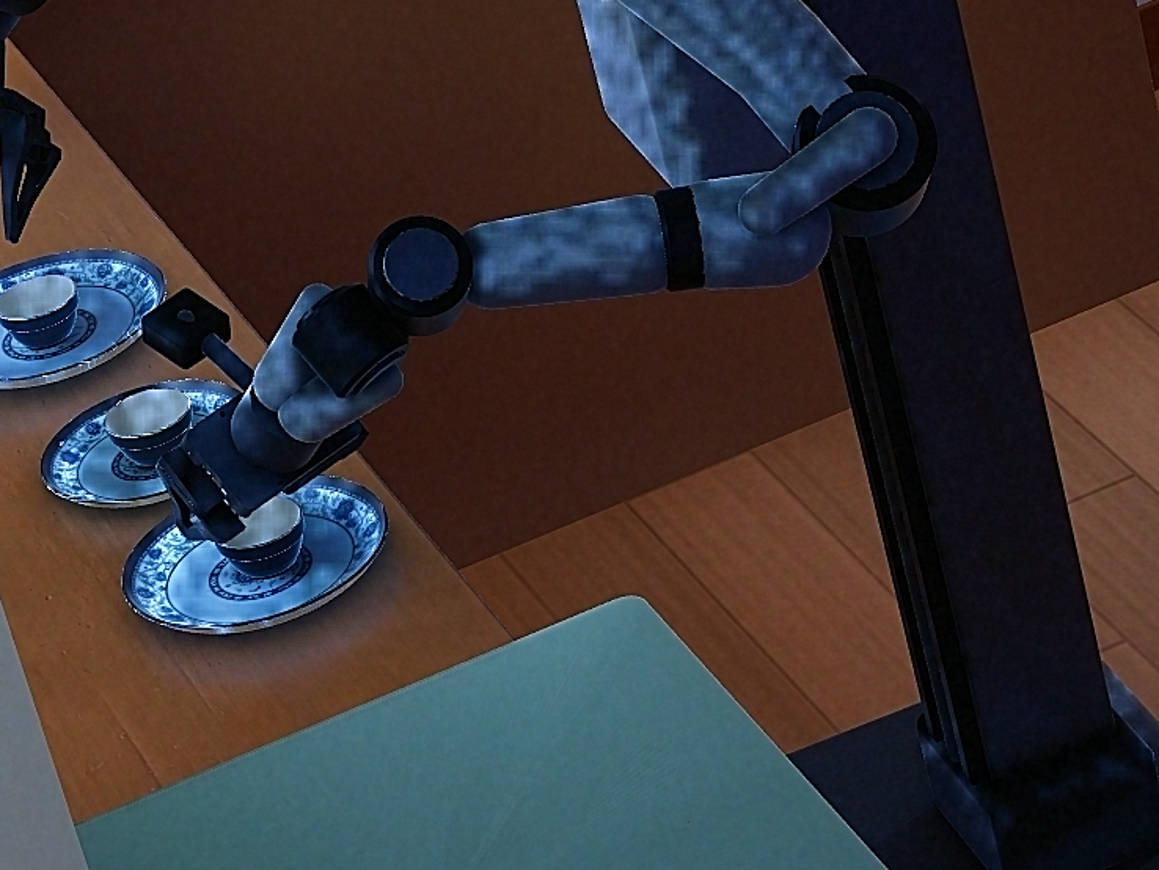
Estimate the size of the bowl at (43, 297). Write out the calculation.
Physical span ≈ 5.7 cm
Edge pixels: (0, 323), (78, 303)
Span in the image = √((78 − 0)² + (323 − 303)²) = 81 px
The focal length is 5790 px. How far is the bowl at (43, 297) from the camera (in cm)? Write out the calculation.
Depth = focal length × physical span ÷ span in the image = 5790 × 5.7 ÷ 81 = 407.4 cm
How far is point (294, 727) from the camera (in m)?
3.585
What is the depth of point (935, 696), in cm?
419.0
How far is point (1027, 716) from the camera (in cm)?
415.9
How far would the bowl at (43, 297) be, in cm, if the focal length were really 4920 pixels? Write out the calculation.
Depth = focal length × physical span ÷ span in the image = 4920 × 5.7 ÷ 81 = 346.2 cm
